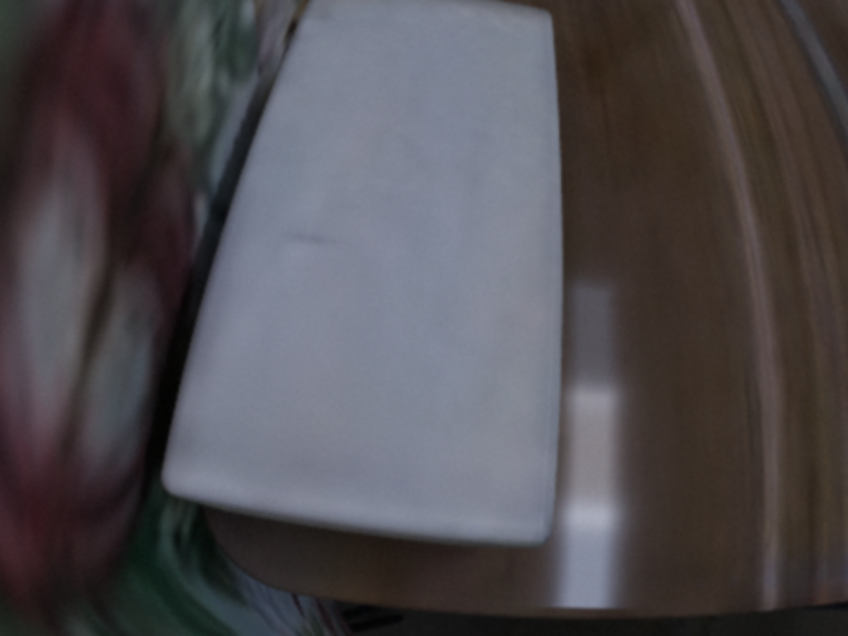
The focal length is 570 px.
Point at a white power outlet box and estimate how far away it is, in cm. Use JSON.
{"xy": [328, 399], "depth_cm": 9.7}
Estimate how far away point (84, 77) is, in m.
0.065
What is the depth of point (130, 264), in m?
0.103
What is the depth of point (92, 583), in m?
0.086
